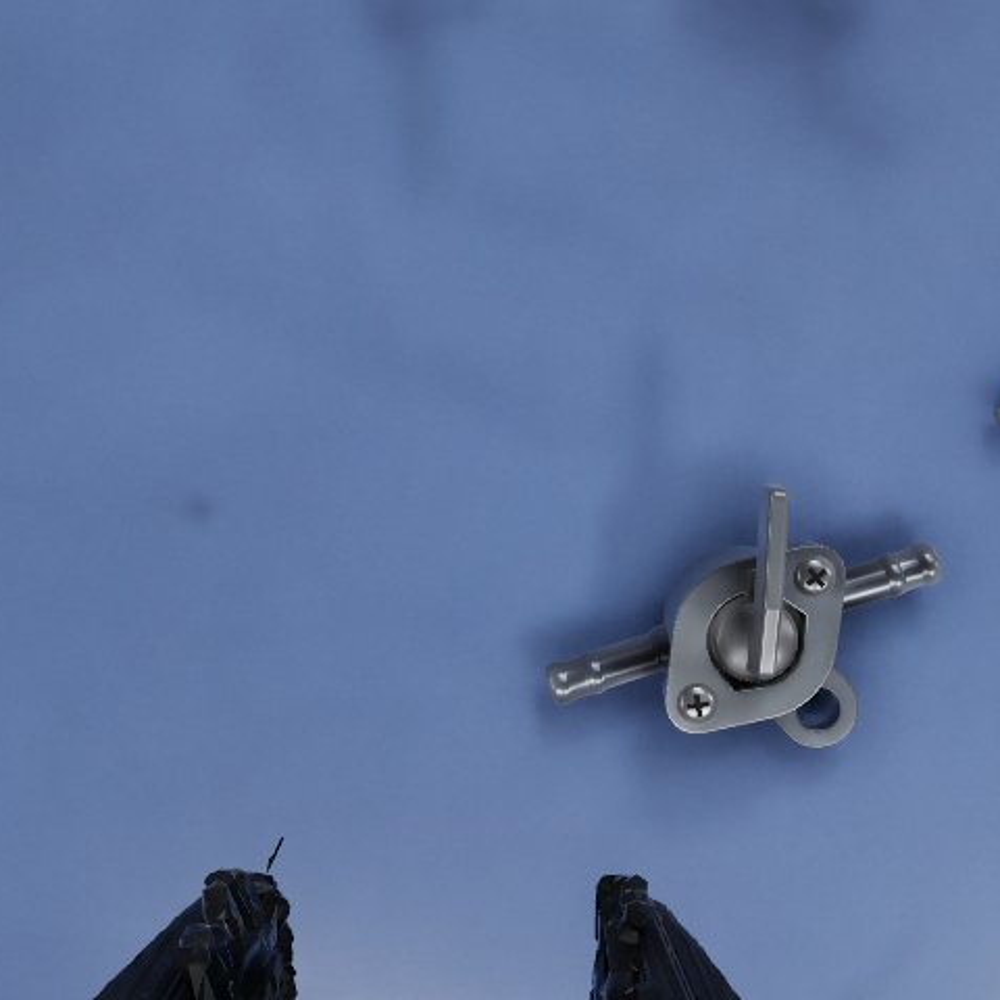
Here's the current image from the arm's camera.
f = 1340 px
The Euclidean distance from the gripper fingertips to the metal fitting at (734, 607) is nine centimetres.
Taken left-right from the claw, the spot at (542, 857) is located one centimetre to the right.
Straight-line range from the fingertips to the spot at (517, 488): ten centimetres.
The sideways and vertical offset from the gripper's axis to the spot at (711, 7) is three centimetres to the right and five centimetres up.
